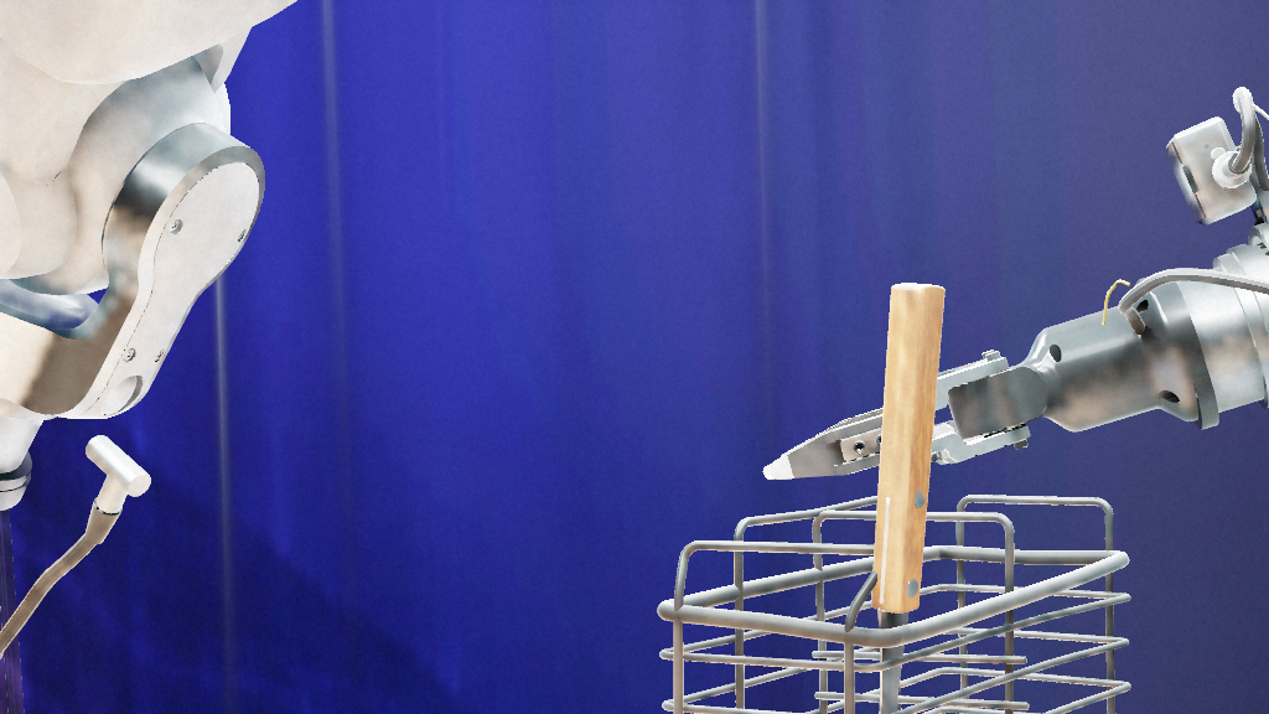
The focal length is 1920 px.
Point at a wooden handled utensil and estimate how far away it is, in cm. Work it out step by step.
Position in the image: (904, 507)
Endpoints: (880, 455), (930, 458)
Apparent size = sqrt((930 - 880)^2 + (458 - 455)^2) = 50 px
Actual size: about 1.6 cm
Distance from the camera = focal length * actual size / apparent size = 1920 * 1.6 / 50 = 61.4 cm
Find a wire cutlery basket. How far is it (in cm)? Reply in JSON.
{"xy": [689, 610], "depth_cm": 60.4}
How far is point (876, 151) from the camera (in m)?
1.743
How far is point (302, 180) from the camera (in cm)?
197.6
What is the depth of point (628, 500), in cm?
182.7
